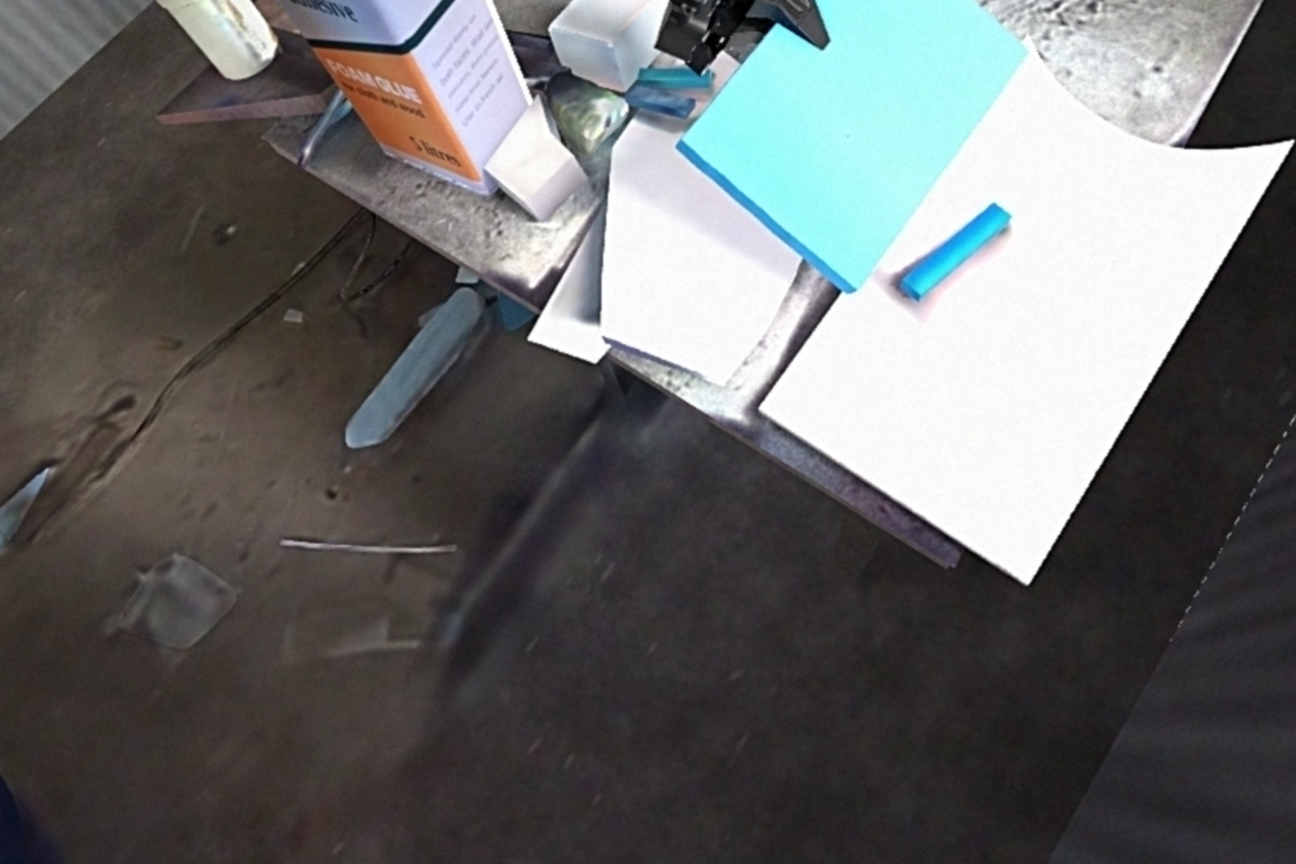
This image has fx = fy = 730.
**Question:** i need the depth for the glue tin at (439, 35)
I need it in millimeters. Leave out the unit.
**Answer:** 616

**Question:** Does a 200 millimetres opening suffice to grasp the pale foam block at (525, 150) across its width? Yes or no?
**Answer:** Yes.

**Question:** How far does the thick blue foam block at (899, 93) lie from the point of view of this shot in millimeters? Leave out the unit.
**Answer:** 600

